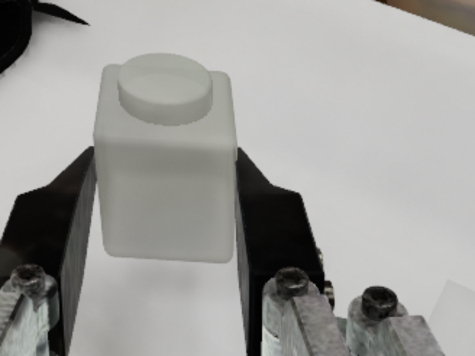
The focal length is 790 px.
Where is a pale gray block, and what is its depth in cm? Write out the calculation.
Pixel: (141, 132)
Edge pixels: (165, 53), (165, 260)
Span in the image = 260 − 53 = 207 px
True span ≈ 5.0 cm
Distance = focal length × true span ÷ span in the image = 790 × 5.0 ÷ 207 = 19.1 cm
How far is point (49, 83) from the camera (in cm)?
29.6
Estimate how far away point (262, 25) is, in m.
0.276
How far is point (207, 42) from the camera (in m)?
0.282
